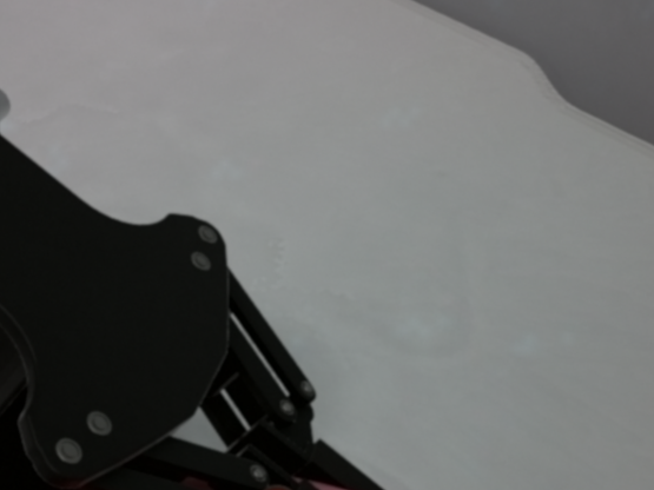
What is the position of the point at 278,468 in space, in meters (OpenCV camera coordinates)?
(-0.010, 0.047, 0.241)

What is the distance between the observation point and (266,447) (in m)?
0.249

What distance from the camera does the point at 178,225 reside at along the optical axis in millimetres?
265

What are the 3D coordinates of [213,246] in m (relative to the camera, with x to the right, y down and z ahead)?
(-0.026, 0.000, 0.268)

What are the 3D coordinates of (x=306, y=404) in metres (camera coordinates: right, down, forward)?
(-0.005, 0.036, 0.260)

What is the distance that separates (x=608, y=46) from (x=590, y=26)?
0.013m

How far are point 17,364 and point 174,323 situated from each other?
3.9 centimetres

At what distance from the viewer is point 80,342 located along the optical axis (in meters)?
0.221

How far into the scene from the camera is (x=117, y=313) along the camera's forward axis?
0.763 ft

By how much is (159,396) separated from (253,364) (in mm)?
34

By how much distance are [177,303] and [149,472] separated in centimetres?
3.9

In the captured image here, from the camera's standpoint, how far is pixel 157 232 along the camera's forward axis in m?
0.258

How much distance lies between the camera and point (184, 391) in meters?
0.231

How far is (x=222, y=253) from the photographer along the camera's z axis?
0.268 m

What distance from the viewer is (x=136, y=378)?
0.736 ft

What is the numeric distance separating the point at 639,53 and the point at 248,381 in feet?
1.143

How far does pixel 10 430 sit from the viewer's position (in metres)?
0.221

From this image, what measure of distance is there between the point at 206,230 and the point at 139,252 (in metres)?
0.024
